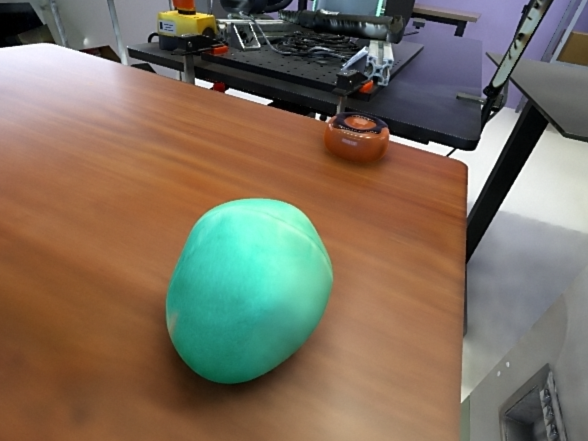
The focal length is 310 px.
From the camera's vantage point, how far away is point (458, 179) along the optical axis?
0.260m

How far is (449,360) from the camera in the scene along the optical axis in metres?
0.141

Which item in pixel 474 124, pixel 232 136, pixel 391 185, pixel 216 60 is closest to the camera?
pixel 391 185

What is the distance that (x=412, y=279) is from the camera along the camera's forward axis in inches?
6.85

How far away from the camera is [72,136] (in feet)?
0.864

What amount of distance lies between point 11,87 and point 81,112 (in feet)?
0.327

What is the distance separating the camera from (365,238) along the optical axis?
0.196 m

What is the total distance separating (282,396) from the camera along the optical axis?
12.8 cm

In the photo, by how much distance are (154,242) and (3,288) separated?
0.208 ft

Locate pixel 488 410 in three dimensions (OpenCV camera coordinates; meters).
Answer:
(0.297, 0.279, 0.474)

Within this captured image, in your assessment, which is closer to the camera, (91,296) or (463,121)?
(91,296)

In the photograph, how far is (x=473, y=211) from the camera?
3.449ft

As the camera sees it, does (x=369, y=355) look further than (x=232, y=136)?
No

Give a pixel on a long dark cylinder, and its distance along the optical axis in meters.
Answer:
[360,28], 0.539 meters

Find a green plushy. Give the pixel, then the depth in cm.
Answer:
(239, 321), 10.0 cm

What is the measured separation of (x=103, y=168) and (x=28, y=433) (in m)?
0.166

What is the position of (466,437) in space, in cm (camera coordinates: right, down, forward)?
(29.0, 34.9, 52.6)

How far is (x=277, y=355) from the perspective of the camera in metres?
0.115

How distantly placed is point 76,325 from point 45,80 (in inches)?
13.29
